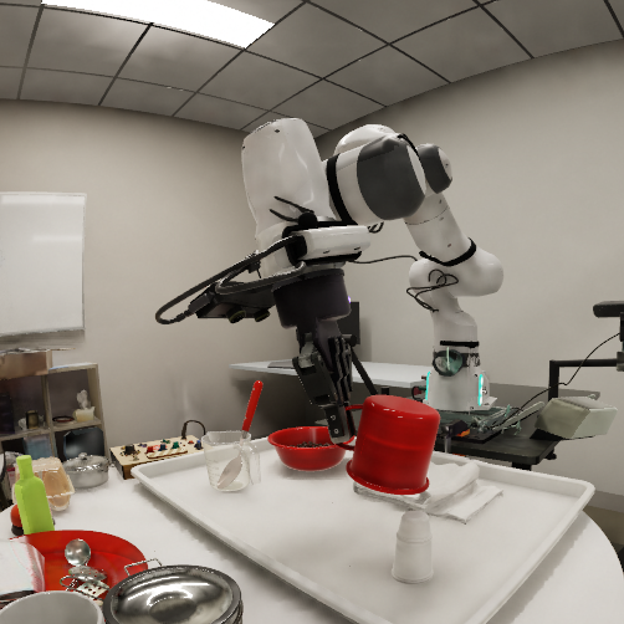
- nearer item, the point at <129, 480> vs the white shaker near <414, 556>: The white shaker near <414, 556>.
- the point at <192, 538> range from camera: 51cm.
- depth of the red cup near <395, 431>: 40cm.
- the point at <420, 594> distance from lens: 36cm.
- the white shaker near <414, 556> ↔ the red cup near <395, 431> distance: 13cm.
